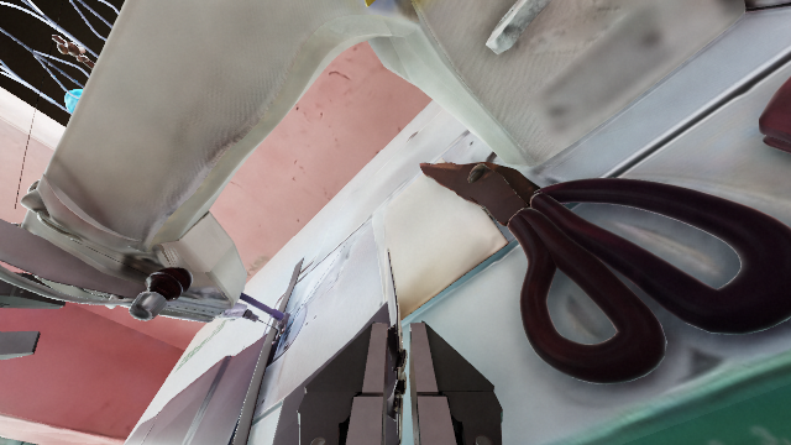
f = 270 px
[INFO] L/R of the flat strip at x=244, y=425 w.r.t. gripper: Left.
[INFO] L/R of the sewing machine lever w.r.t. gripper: Right.
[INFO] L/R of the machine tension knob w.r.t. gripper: Left.
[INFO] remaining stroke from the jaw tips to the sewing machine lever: 0.026 m.
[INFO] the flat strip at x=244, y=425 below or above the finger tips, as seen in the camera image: Below.
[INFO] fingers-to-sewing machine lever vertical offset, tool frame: Up by 0.134 m.
